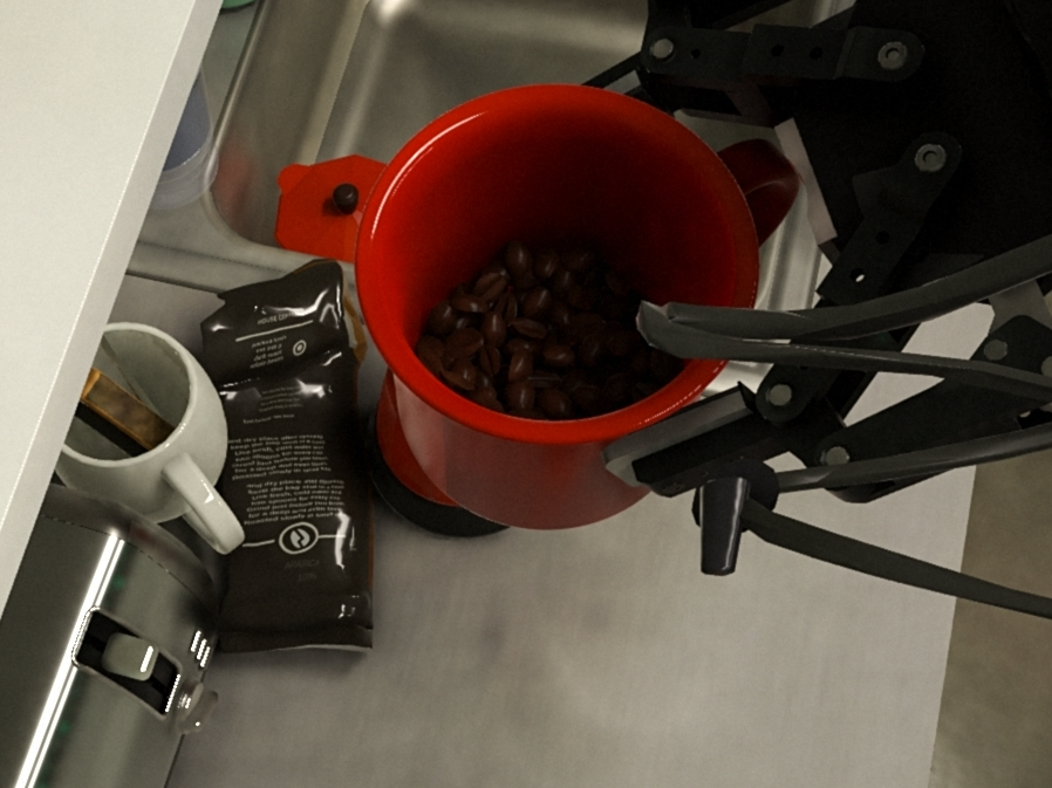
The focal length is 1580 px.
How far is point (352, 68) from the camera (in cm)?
123.7
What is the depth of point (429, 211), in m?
0.382
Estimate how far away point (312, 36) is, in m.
1.162
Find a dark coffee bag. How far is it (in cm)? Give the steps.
Location: (295, 321)
Edge pixels: (280, 277), (301, 648)
Size in pixels = sqrt((301 - 280)^2 + (648 - 277)^2) = 372 px
Real size ≈ 21.7 cm
Depth = focal length * real size / size in pixels = 1580 * 21.7 / 372 = 92.2 cm
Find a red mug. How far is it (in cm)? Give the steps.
Location: (471, 299)
Edge pixels: (463, 506), (622, 94)
Size in pixels = sqrt((622 - 463)^2 + (506 - 94)^2) = 442 px
Real size ≈ 10.8 cm
Depth = focal length * real size / size in pixels = 1580 * 10.8 / 442 = 38.6 cm
